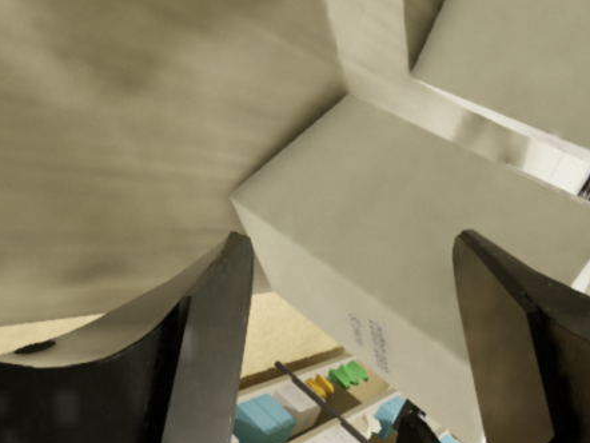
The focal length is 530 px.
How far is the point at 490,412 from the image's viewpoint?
11.6cm

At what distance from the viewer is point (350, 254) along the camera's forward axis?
0.225 metres

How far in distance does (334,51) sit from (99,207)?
0.442 ft

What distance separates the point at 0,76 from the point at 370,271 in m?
0.145

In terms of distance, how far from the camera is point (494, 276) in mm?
105

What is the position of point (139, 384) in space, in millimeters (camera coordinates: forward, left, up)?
(82, 23, -25)

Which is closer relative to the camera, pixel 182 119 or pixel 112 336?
pixel 112 336

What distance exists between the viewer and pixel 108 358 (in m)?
0.072

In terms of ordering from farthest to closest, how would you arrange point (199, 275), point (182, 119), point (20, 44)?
point (182, 119) > point (20, 44) > point (199, 275)

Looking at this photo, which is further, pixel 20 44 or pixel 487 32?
pixel 487 32

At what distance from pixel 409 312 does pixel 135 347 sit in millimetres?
141

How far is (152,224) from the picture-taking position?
236mm

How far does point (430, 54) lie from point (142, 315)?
273 mm

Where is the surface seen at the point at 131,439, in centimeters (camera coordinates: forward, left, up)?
(8.0, 2.4, -3.2)

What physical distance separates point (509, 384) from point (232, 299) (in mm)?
65

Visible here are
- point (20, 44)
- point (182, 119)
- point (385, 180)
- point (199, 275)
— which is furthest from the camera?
point (385, 180)

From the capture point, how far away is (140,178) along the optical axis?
0.218 metres

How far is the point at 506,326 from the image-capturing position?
9.9 cm

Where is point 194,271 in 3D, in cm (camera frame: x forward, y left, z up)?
(11.7, 2.2, -1.1)

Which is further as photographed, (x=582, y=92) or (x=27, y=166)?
(x=582, y=92)

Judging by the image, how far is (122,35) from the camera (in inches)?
7.21

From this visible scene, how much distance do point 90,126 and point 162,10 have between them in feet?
0.157

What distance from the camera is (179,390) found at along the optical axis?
92 mm
